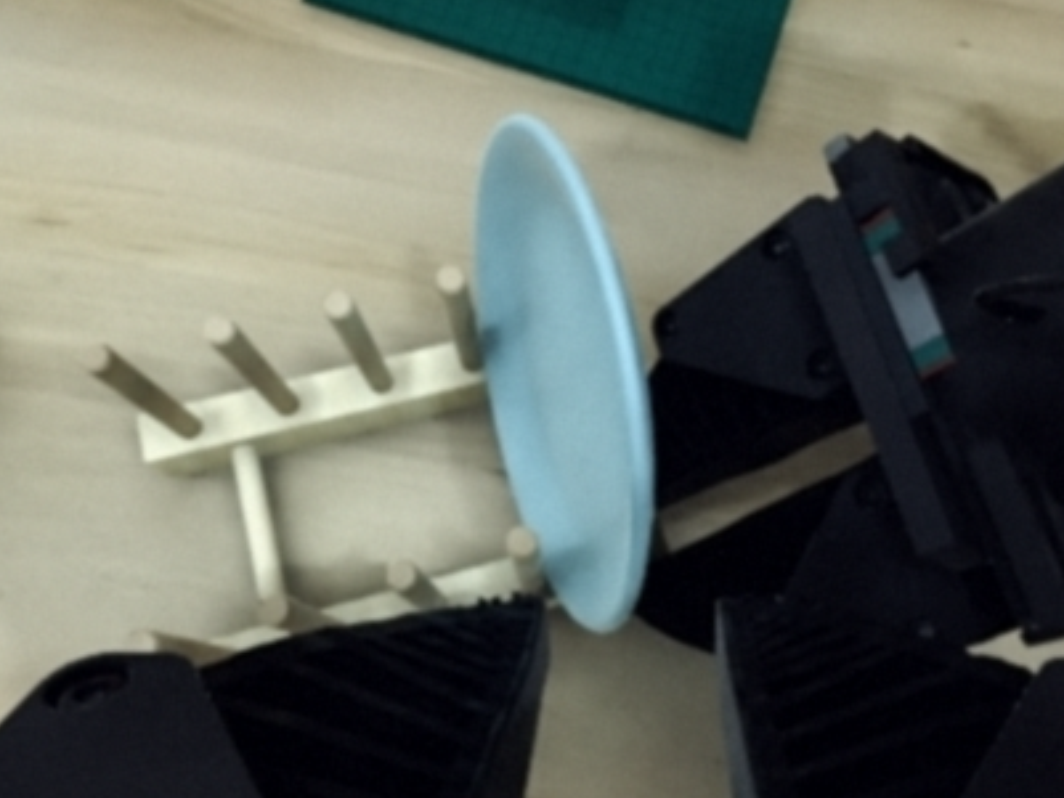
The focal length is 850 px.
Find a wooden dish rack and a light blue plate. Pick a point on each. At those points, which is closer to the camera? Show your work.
Wooden dish rack: pixel (428, 380), depth ≈ 24.4 cm
Light blue plate: pixel (582, 364), depth ≈ 18.6 cm
Comparison: 18.6 < 24.4
Closer: light blue plate
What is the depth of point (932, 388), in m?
0.15
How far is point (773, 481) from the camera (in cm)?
26.4
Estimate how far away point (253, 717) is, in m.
0.09
